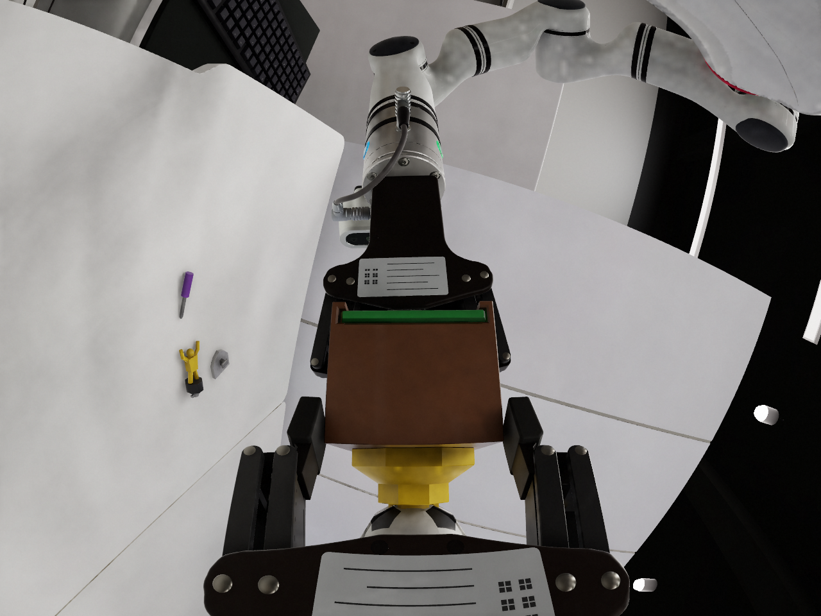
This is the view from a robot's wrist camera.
Please say if pixel (458, 351) is on the left or right of the tool. Tell me briefly.

For pixel (458, 351), it's right.

Please say if pixel (33, 362) is on the left or right of the tool. Tell me briefly.

For pixel (33, 362), it's left.

Please say if pixel (348, 213) is on the left or right of the tool. Tell me briefly.

For pixel (348, 213), it's left.

Quick check: fingertips to pixel (33, 362), along the approach axis, how far in cm? A rough figure will do. Tell me briefly.

6 cm more.

